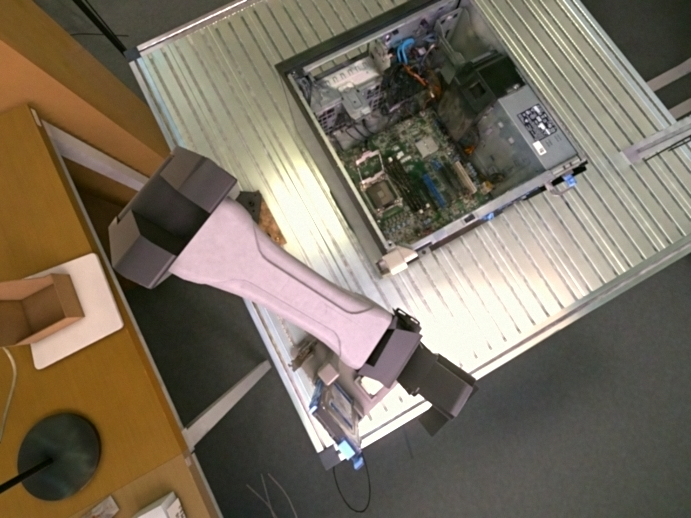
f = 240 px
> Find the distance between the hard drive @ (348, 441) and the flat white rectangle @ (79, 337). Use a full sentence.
The vector from the hard drive @ (348, 441) to the flat white rectangle @ (79, 337) has a length of 29.8 inches.
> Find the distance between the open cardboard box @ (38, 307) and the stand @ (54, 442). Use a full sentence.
The vector from the open cardboard box @ (38, 307) to the stand @ (54, 442) has a length of 13.6 inches.
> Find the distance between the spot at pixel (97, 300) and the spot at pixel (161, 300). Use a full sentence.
The vector from the spot at pixel (97, 300) to the spot at pixel (161, 300) has a length of 34.4 inches.
